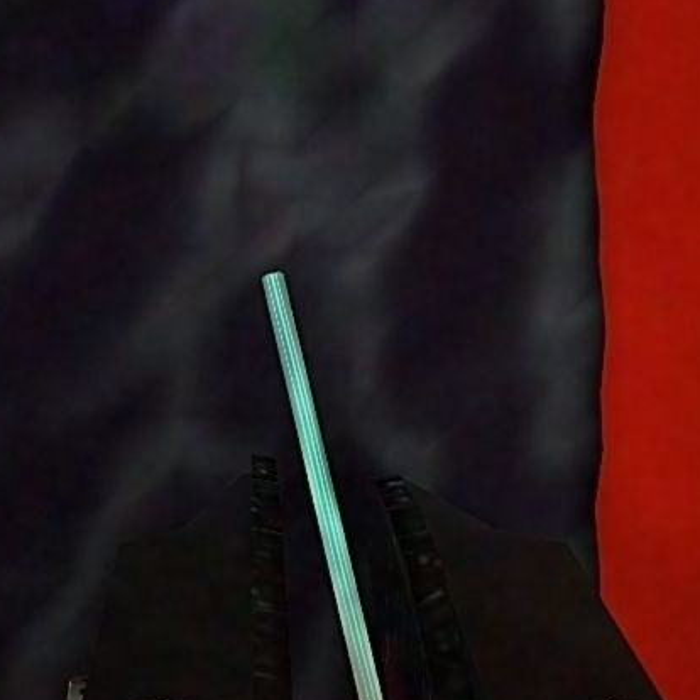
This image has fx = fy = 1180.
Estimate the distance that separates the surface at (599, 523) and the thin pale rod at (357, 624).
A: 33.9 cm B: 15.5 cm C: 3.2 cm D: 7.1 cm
C: 3.2 cm
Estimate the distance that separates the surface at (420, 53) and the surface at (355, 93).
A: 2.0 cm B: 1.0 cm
B: 1.0 cm
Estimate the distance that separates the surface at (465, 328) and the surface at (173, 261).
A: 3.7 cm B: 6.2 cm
A: 3.7 cm
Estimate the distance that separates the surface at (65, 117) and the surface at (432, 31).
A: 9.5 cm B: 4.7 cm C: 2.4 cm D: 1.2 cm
B: 4.7 cm
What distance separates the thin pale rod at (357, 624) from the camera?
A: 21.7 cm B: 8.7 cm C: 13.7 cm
C: 13.7 cm
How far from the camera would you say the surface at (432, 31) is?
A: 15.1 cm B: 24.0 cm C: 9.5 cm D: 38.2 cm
A: 15.1 cm
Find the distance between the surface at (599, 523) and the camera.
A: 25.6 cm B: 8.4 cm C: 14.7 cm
C: 14.7 cm
